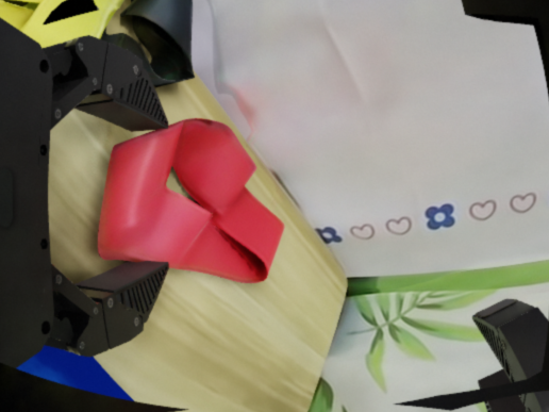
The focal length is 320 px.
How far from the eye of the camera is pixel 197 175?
0.238 meters

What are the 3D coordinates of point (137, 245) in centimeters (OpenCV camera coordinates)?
(-8.6, 2.5, 18.6)

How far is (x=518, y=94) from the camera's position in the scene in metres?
0.164

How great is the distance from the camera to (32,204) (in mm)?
63

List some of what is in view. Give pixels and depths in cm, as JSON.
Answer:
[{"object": "red resistance band", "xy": [237, 249], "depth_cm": 26.6}]

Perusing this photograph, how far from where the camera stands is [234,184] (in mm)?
251

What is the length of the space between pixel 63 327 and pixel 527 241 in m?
0.374

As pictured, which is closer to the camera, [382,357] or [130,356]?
[130,356]

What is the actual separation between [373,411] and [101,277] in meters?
0.279

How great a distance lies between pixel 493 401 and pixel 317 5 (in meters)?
0.321

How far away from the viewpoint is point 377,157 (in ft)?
0.877

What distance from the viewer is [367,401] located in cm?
27.4

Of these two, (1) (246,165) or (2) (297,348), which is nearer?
(1) (246,165)

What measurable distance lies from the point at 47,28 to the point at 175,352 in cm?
23.6

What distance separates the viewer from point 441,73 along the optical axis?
18.9 centimetres

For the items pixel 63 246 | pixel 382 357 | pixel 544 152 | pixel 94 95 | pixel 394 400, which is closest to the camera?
pixel 94 95

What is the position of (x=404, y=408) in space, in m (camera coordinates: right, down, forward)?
(0.124, 0.198, 0.246)

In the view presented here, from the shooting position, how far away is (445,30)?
0.170 metres
